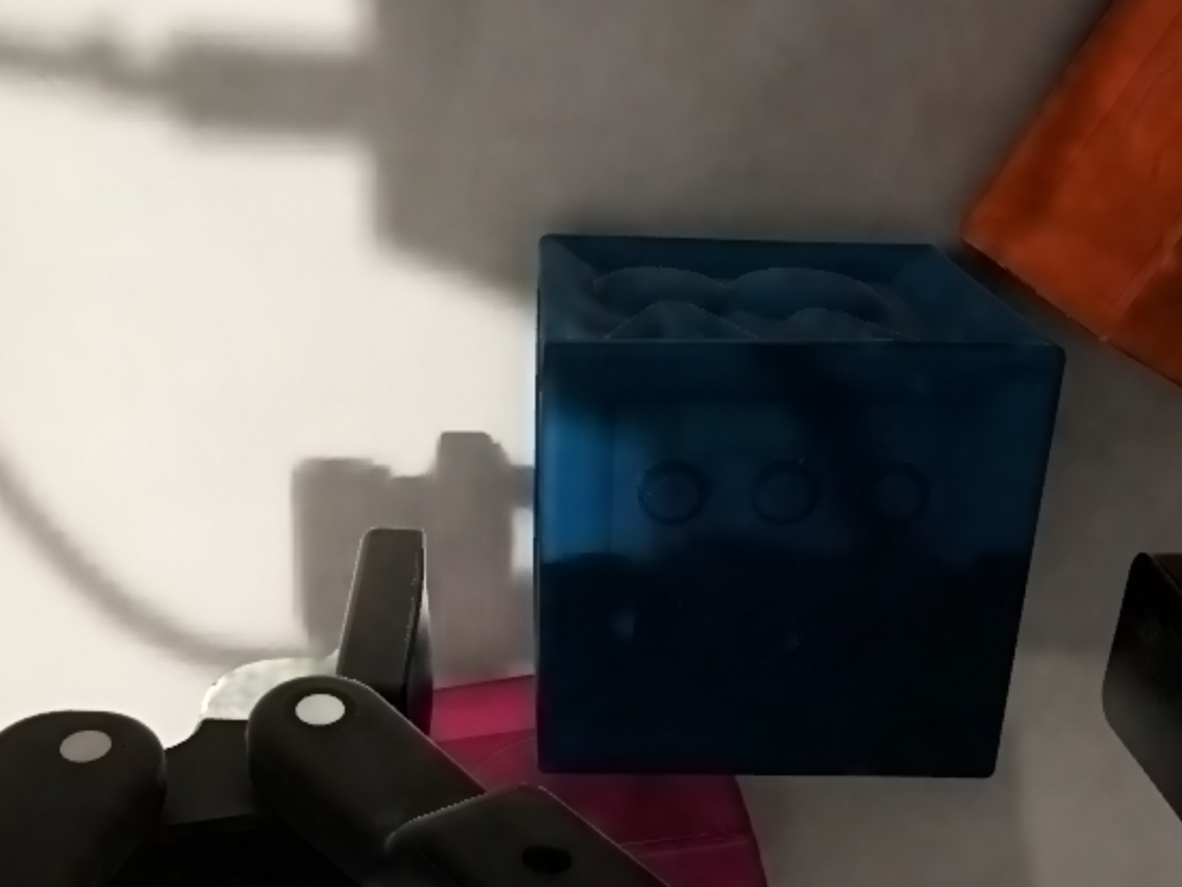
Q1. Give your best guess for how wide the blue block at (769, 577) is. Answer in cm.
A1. 5.5 centimeters

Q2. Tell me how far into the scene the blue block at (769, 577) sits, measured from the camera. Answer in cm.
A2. 16.3 centimeters

